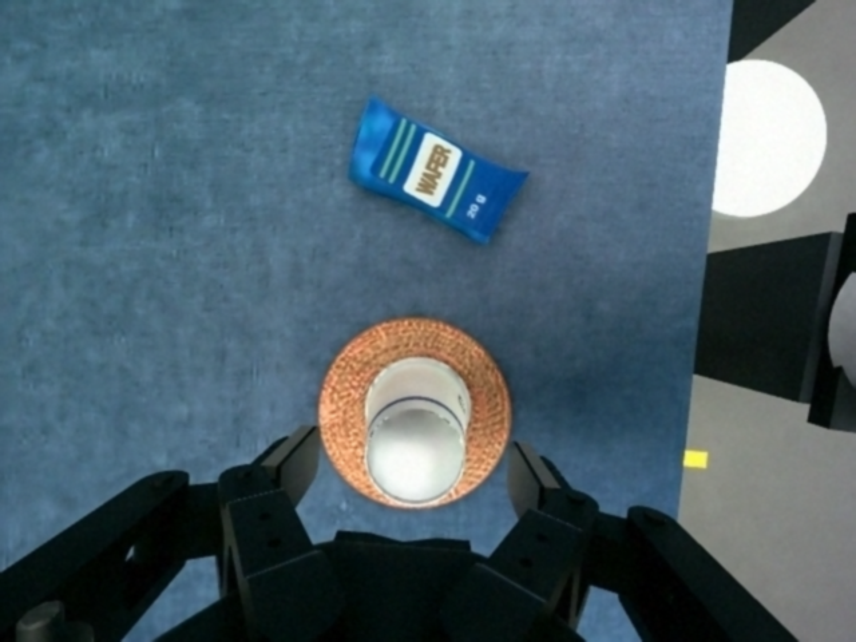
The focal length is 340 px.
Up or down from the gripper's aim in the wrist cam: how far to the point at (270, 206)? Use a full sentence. Measured in the wrist cam image, the point at (270, 206)'s vertical distance from the end effector's aim line is 13.9 cm up.
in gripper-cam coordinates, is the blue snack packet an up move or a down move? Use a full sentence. To line up on the blue snack packet, the camera view shows the gripper should go up.
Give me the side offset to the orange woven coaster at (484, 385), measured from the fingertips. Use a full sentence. I need to move sideways to line up with the orange woven coaster, and the move is 5.1 cm right.
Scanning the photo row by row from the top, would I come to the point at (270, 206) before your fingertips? Yes.
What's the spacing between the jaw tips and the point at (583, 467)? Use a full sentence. The separation between the fingertips and the point at (583, 467) measures 20.4 cm.
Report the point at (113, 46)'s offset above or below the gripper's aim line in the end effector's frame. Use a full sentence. Viewed through the wrist-mounted camera, the point at (113, 46) is displaced vertically from the gripper's boresight by 26.4 cm up.
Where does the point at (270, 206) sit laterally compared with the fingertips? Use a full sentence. The lateral shift required before the jaws line up with the point at (270, 206) is 12.2 cm left.
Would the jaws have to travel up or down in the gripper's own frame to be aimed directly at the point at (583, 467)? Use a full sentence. To aim directly at the point at (583, 467), the end effector must shift, in its own frame, down.
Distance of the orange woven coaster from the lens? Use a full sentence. The image puts the orange woven coaster at a depth of 27.5 cm.
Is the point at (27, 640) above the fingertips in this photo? No.
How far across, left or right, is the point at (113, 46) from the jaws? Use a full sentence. Laterally, the point at (113, 46) lies away from the gripper tips by 24.4 cm left.
